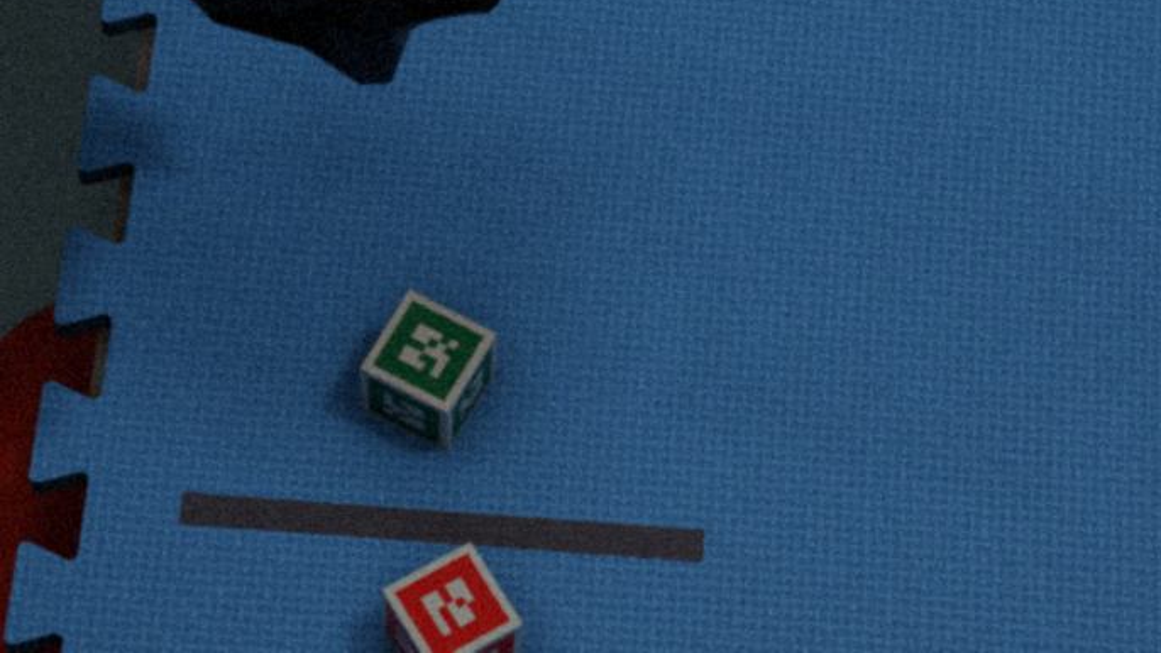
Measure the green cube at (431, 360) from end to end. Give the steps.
Real span ~ 4.4 cm
Edges: (397, 427), (456, 314)
Span in pixels = sqrt((456 - 397)**2 + (427 - 314)**2) = 127 px
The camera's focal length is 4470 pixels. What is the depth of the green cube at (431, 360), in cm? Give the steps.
Distance from the camera = focal length * real span / span in pixels = 4470 * 4.4 / 127 = 154.9 cm
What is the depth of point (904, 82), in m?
1.541
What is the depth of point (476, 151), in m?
1.521
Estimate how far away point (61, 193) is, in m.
2.056
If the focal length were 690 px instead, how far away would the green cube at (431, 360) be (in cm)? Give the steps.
Distance from the camera = focal length * real span / span in pixels = 690 * 4.4 / 127 = 23.9 cm
